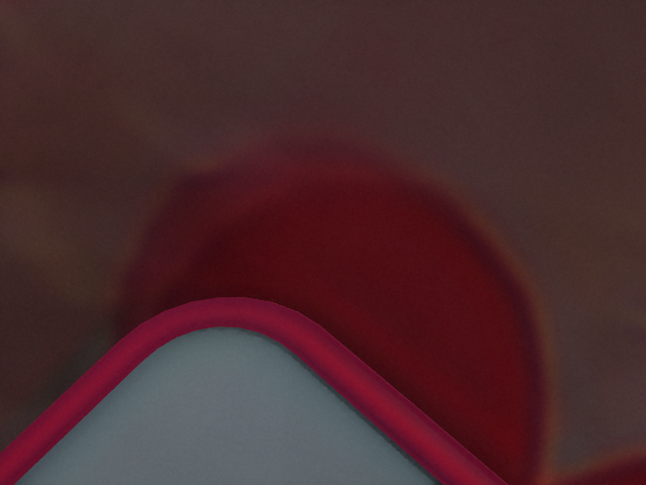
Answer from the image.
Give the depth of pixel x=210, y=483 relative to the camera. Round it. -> around 0.13 m
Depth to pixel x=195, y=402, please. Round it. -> around 0.13 m
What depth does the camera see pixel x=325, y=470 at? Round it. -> around 0.13 m
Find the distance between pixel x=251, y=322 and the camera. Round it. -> around 0.14 m
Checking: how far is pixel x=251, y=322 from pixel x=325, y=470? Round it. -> around 0.03 m
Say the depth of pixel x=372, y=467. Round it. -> around 0.13 m
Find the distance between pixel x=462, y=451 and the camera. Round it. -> around 0.13 m
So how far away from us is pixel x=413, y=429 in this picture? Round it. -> around 0.13 m
